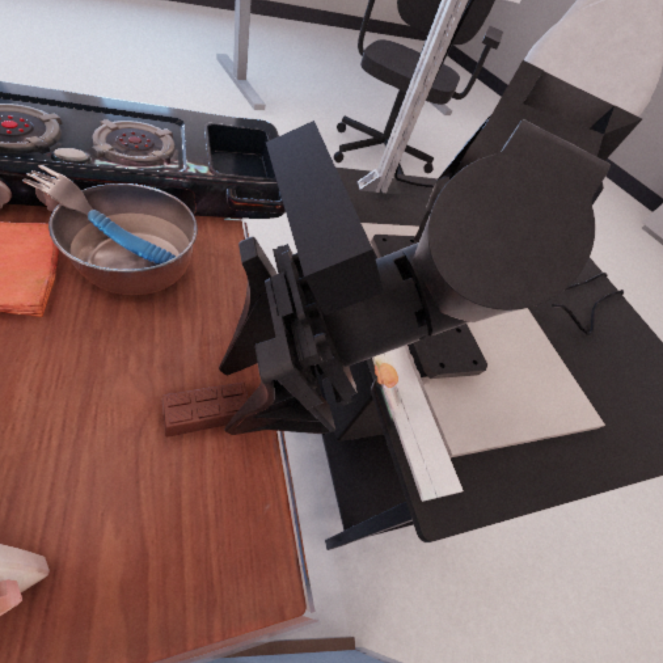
the chocolate @ 184,408 distance from viewpoint:
0.271 m
estimated depth of the blue handled utensil @ 71,193:
0.320 m
distance camera to the point at 322,257:
0.125 m
